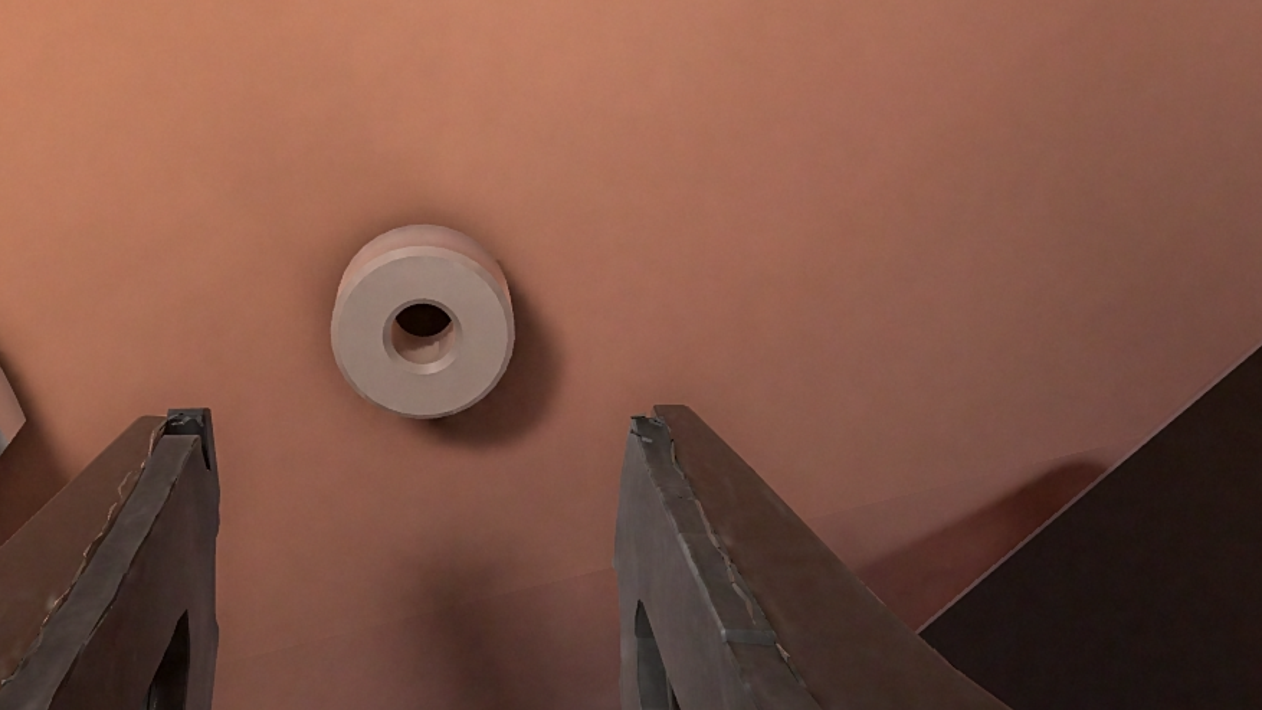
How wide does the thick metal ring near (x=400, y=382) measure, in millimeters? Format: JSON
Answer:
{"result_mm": 17}
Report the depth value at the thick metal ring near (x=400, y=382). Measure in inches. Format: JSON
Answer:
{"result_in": 4.6}
